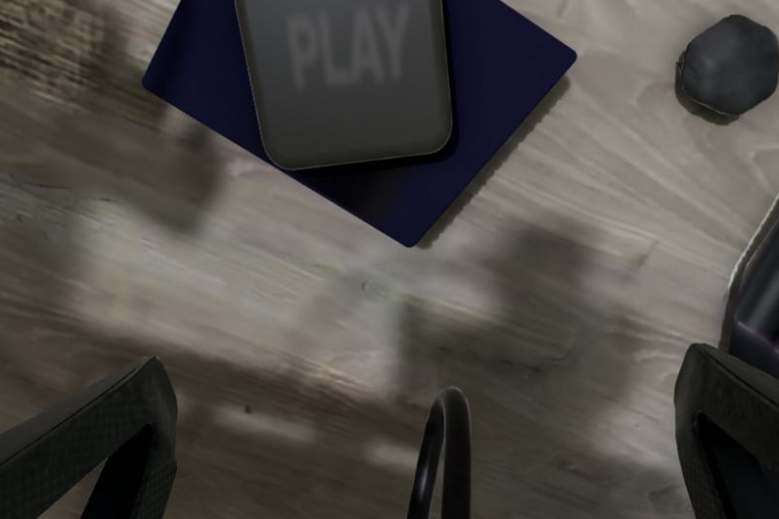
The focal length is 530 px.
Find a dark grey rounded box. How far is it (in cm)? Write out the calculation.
Location: (304, 49)
Edges: (247, 70), (446, 48)
Apparent size = sqrt((446 - 247)**2 + (70 - 48)**2) = 200 px
Actual size ~ 8.6 cm
Depth = focal length * actual size / apparent size = 530 * 8.6 / 200 = 22.8 cm
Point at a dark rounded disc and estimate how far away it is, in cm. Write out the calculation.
Location: (734, 81)
Edges: (706, 28), (759, 104)
Apparent size = sqrt((759 - 706)**2 + (104 - 28)**2) = 93 px
Actual size ~ 4.9 cm
Depth = focal length * actual size / apparent size = 530 * 4.9 / 93 = 27.9 cm
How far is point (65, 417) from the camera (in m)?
0.07
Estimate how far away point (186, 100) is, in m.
0.26
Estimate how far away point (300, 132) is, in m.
0.24
